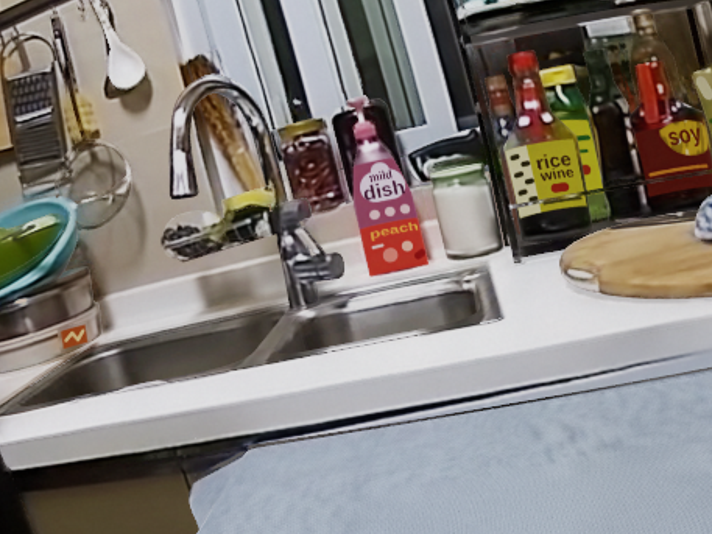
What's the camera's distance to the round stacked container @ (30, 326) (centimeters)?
117.5
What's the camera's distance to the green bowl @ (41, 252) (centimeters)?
114.2
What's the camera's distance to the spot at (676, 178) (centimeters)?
105.7
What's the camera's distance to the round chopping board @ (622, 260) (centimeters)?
84.9
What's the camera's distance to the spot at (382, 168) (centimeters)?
121.3
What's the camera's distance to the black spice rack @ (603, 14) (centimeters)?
108.4
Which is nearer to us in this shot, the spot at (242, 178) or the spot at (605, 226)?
spot at (605, 226)
